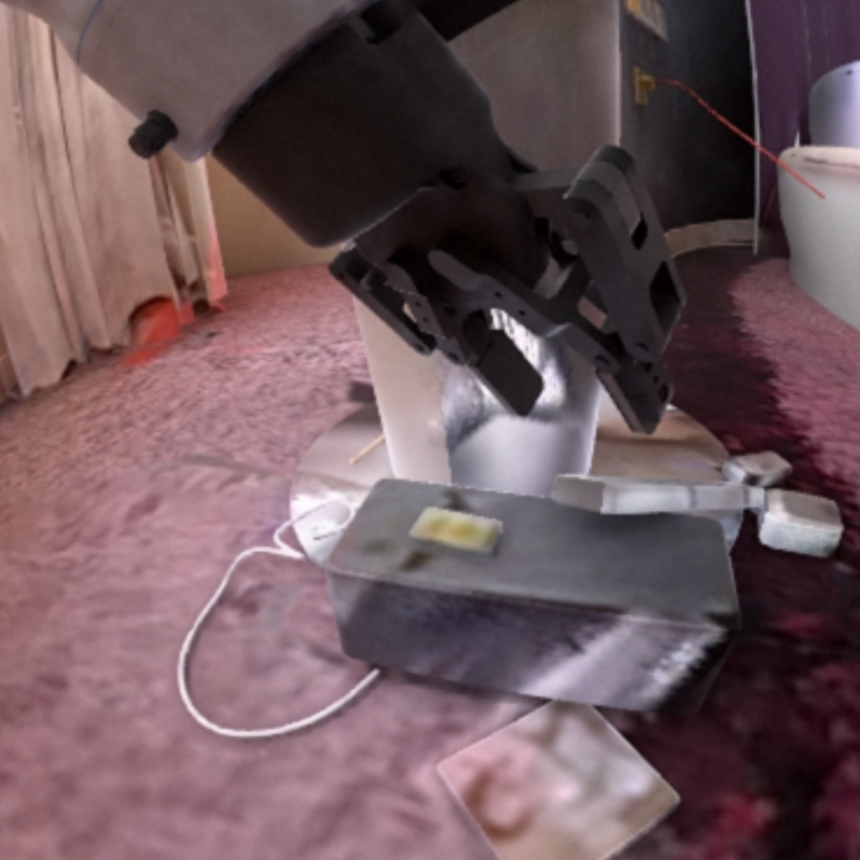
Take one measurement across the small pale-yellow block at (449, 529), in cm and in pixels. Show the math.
True size ≈ 4.1 cm
Opposite edges: (415, 523), (497, 539)
Size in pixels = √((497 - 415)² + (539 - 523)²) = 84 px
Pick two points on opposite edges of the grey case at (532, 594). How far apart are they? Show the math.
True size ≈ 10.3 cm
Opposite edges: (520, 693), (544, 497)
Size in pixels = √((544 - 520)² + (693 - 497)²) = 197 px
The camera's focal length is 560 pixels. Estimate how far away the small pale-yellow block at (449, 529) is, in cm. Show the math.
Depth = focal length · true size / size in pixels = 560 · 4.1 / 84 = 27.3 cm
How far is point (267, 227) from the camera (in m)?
1.488
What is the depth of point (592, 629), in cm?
22.7
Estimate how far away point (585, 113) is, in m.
0.256
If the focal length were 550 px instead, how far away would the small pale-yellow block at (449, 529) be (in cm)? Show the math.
Depth = focal length · true size / size in pixels = 550 · 4.1 / 84 = 26.8 cm
